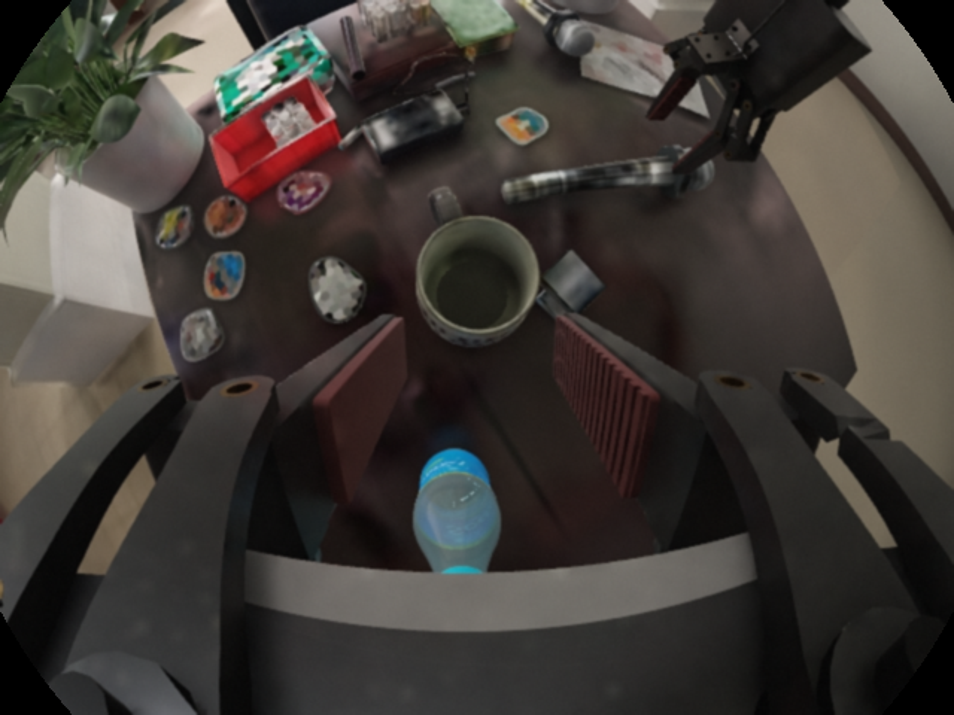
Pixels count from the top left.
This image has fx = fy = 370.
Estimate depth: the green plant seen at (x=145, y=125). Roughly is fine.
About 23 cm
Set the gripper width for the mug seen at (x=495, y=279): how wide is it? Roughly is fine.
About 9 cm
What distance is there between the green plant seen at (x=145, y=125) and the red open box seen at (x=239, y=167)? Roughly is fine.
About 14 cm
